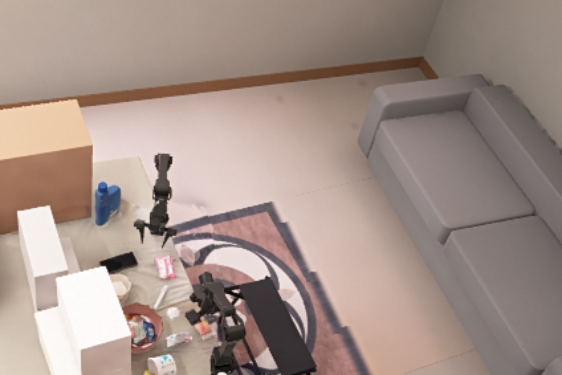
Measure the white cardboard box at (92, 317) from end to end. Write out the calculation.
Physical span: about 38.5 cm
Opposite edges: (79, 273), (110, 372)
Span in the image = sqrt((110 - 79)^2 + (372 - 273)^2) = 104 px
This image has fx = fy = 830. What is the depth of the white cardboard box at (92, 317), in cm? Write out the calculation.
Distance = focal length * physical span / span in the image = 830 * 38.5 / 104 = 307.3 cm
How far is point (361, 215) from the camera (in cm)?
476.4
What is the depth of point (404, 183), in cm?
461.7
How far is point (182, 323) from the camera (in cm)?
352.3
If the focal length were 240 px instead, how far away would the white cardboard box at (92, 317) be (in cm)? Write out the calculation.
Distance = focal length * physical span / span in the image = 240 * 38.5 / 104 = 88.8 cm
